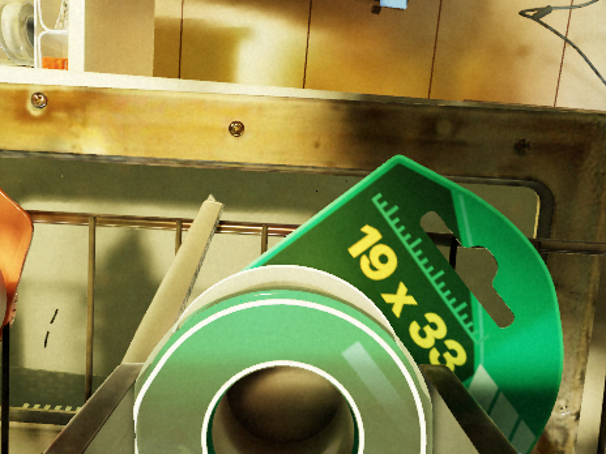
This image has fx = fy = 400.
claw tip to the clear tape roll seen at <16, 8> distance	436 mm
